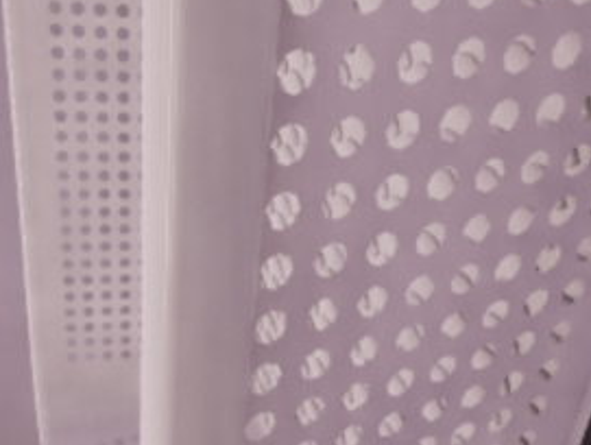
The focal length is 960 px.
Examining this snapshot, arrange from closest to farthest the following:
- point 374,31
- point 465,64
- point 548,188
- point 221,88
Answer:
point 221,88
point 374,31
point 548,188
point 465,64

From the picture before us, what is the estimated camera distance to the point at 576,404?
0.564 ft

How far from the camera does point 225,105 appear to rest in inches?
3.24

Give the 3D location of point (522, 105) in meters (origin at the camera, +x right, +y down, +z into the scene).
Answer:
(0.027, -0.014, 0.124)

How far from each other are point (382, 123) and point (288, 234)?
0.016 meters

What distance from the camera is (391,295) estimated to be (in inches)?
5.05

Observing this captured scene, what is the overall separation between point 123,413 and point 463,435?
21.9 cm

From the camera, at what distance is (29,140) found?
13.97 inches

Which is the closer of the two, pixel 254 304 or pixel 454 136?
pixel 254 304

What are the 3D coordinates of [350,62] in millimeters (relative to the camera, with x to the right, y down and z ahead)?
(14, -44, 274)

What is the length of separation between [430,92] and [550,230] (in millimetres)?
37

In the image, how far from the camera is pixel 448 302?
0.136m

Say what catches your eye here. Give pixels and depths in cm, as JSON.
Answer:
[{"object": "white plastic basket", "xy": [539, 38], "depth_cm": 12.0}]

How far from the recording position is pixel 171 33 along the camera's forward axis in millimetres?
79

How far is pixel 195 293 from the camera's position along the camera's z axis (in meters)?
0.092

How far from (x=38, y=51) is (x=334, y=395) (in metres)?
0.242

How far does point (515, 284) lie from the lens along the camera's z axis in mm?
143
